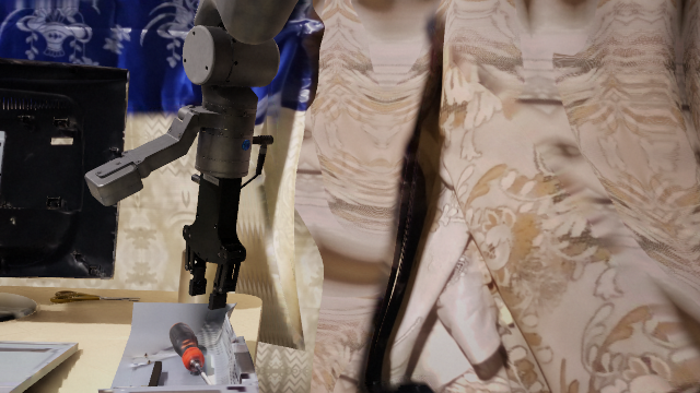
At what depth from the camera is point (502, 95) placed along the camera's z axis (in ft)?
4.221

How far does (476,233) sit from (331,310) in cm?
39.7

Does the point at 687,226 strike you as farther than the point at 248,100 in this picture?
Yes

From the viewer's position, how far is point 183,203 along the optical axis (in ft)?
4.262

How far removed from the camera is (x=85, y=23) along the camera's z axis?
1152 mm

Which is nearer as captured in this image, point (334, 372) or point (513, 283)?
point (513, 283)

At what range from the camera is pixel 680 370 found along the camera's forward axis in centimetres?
115.4

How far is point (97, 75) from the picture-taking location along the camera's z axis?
110.0 cm

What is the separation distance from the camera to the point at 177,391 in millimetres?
712

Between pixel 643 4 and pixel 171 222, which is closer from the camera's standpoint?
pixel 643 4

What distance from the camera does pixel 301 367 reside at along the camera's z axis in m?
1.457

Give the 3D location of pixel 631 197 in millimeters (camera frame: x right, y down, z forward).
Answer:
(450, 1, 1217)

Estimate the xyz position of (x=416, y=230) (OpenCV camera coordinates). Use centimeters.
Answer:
(12.6, 6.6, 144.7)

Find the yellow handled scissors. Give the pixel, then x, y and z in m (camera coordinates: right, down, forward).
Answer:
[76,295], at (-0.429, 0.155, 1.191)

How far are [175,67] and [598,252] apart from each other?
728mm

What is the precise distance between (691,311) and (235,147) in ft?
2.568

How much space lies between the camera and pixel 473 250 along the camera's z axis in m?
1.292

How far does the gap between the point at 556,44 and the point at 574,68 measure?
5.1 cm
